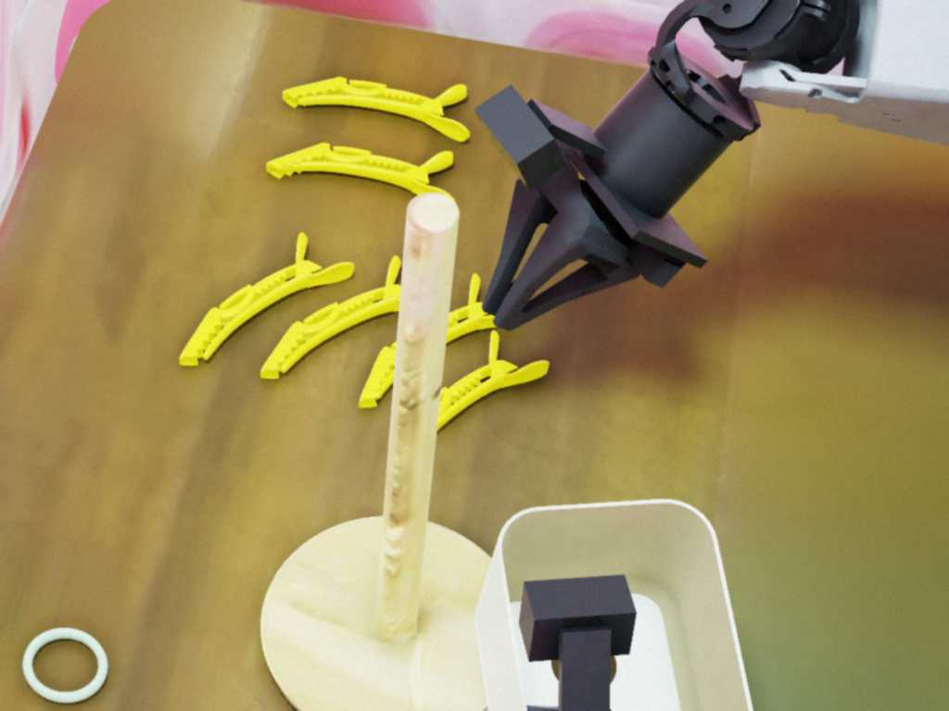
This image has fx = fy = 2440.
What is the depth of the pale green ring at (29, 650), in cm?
122.0
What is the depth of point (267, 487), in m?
1.314
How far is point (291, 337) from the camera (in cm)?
136.2
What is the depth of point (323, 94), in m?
1.484
